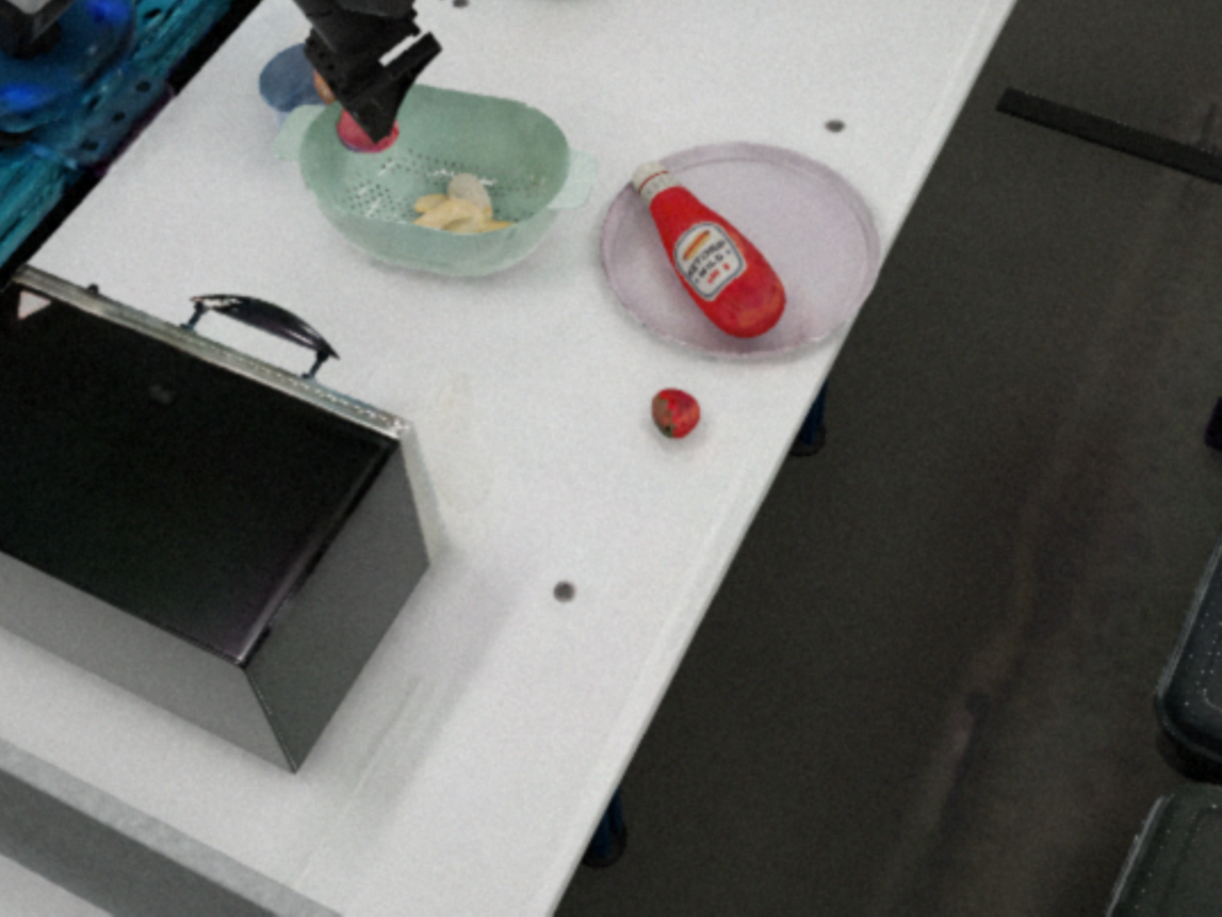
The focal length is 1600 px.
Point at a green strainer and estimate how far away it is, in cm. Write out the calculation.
Pixel: (484, 142)
Edges: (273, 152), (583, 204)
Apparent span = sqrt((583 - 273)^2 + (204 - 152)^2) = 314 px
True span ≈ 30.4 cm
Distance = focal length * true span / apparent span = 1600 * 30.4 / 314 = 154.9 cm
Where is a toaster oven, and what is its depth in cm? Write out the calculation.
Pixel: (160, 496)
Edges: (69, 661), (252, 296)
Apparent span = sqrt((252 - 69)^2 + (661 - 296)^2) = 408 px
True span ≈ 32.5 cm
Distance = focal length * true span / apparent span = 1600 * 32.5 / 408 = 127.5 cm
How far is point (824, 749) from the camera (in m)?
1.862
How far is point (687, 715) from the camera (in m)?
1.895
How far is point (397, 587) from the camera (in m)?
1.300
